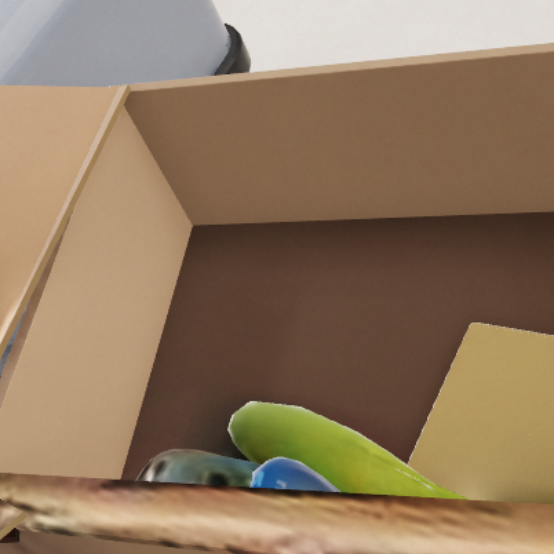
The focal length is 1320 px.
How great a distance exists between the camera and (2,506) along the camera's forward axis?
55.8 cm

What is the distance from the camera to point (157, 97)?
2.446 ft

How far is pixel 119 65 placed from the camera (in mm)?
1060

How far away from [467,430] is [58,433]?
20.2 centimetres

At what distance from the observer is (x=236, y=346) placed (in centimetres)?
74.2

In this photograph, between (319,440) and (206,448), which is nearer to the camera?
(319,440)

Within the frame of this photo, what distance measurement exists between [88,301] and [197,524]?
209mm

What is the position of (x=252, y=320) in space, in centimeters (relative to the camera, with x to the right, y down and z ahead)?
(-1.4, 2.5, 75.1)

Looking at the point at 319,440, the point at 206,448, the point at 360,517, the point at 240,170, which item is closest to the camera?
the point at 360,517

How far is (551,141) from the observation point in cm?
68.7

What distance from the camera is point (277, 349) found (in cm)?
72.9

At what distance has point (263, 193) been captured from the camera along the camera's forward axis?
2.574 feet

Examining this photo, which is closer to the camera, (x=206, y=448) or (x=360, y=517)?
(x=360, y=517)

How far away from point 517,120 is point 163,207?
0.23 metres

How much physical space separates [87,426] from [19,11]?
0.41 meters

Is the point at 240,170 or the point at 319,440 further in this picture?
the point at 240,170

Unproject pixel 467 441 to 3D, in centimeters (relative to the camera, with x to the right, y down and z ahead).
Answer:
(9.0, 7.8, 62.5)

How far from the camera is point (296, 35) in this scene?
1421 mm

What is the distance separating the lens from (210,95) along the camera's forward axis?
73.2 cm

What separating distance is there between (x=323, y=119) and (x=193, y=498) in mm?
267

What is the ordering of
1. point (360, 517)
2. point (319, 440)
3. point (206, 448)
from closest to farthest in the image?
1. point (360, 517)
2. point (319, 440)
3. point (206, 448)

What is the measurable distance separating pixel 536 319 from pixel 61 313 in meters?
0.24

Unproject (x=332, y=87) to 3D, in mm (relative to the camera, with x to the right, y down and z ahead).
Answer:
(30, -101, 701)
